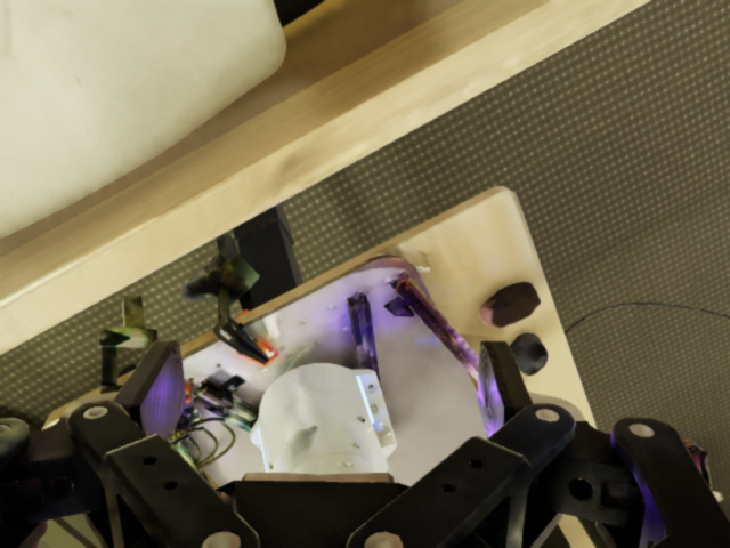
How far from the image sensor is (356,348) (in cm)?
82.9

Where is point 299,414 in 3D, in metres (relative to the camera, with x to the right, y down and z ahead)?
(-0.078, 0.167, 0.753)

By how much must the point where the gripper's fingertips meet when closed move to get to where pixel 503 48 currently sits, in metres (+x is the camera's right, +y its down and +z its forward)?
(0.058, -0.103, 0.021)

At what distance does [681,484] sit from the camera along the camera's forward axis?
11.7 centimetres

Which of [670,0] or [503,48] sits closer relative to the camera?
[503,48]

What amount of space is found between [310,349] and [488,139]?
0.972 meters

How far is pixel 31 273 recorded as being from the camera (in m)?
0.231

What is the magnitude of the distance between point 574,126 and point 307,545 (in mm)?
1697

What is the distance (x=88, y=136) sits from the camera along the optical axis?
0.747 feet

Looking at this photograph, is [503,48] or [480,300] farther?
[480,300]

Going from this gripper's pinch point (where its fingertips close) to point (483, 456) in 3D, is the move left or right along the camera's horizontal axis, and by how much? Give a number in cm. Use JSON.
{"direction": "right", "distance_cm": 3.2}

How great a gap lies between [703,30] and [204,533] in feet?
6.103

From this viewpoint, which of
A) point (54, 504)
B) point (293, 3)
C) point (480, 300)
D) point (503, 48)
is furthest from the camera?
point (480, 300)

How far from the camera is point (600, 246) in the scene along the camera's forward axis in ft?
6.137

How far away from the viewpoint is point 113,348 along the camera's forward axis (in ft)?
2.880

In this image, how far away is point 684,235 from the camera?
1.930m

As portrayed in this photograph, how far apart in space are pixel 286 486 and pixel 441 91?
151mm

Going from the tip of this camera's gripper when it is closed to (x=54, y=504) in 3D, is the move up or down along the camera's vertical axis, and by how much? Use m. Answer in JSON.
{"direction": "down", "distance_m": 0.024}

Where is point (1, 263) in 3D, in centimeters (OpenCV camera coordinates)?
(-14.6, -0.4, 25.5)

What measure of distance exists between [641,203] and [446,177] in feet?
2.032

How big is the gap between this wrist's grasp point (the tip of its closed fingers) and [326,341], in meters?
0.645

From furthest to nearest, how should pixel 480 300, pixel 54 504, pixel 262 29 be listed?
pixel 480 300, pixel 262 29, pixel 54 504

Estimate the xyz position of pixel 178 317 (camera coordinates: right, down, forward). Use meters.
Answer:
(-0.489, 0.115, 1.659)

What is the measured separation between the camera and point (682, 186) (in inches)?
72.15

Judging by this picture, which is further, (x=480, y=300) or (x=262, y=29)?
(x=480, y=300)

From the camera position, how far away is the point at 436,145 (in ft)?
5.208

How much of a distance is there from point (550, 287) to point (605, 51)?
0.680 metres
